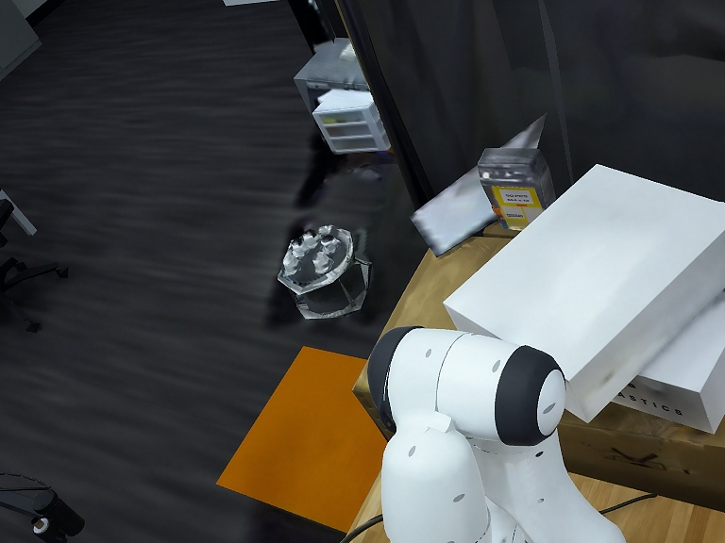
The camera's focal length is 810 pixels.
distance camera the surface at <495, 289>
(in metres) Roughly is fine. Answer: Approximately 1.4 m
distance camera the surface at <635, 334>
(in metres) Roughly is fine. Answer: Approximately 1.3 m
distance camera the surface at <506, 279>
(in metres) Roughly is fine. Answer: Approximately 1.5 m
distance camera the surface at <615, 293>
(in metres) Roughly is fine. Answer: Approximately 1.3 m
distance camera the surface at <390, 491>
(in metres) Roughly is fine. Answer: Approximately 0.8 m
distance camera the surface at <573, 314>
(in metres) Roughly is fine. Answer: Approximately 1.3 m
